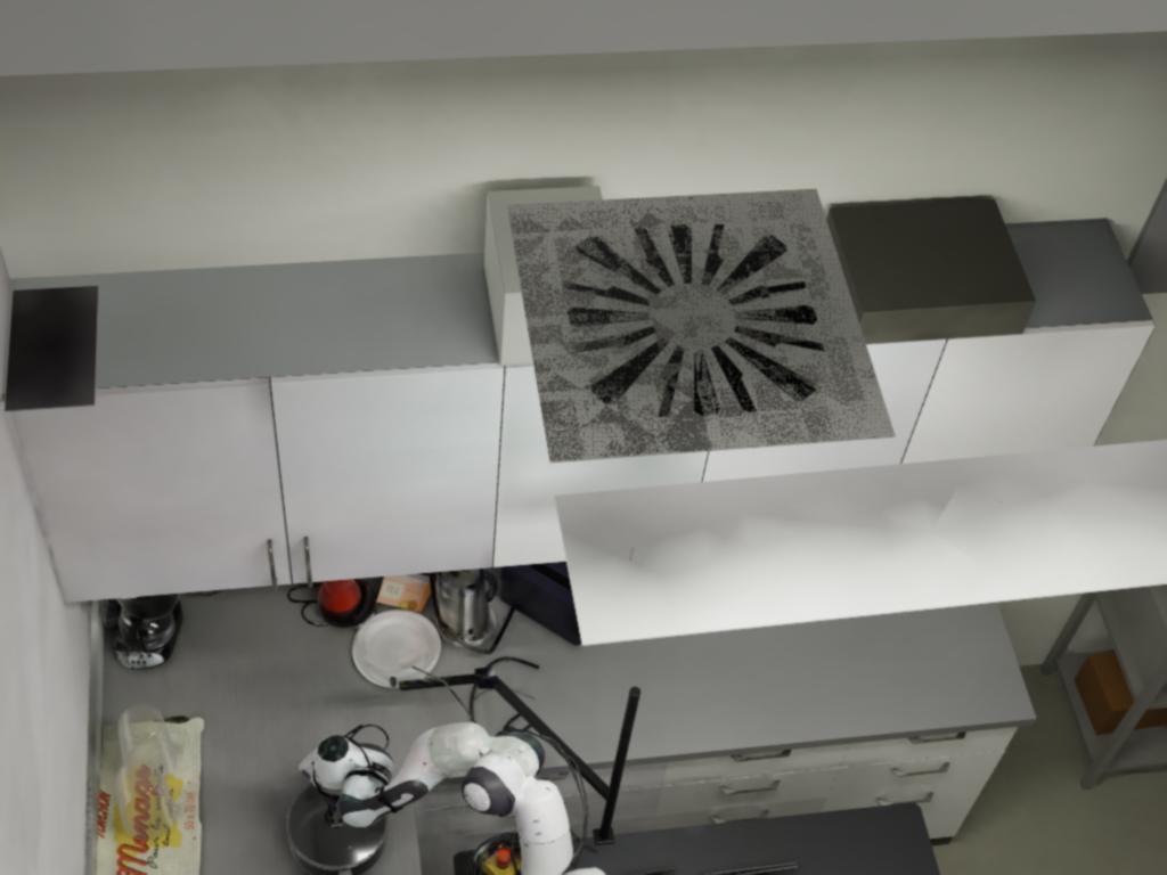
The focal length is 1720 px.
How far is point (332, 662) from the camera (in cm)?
455.2
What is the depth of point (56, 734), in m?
3.802
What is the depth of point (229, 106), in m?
3.343
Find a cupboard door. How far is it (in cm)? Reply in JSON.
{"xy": [179, 474], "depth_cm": 370.7}
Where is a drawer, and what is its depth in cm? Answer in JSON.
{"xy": [963, 774], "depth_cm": 489.0}
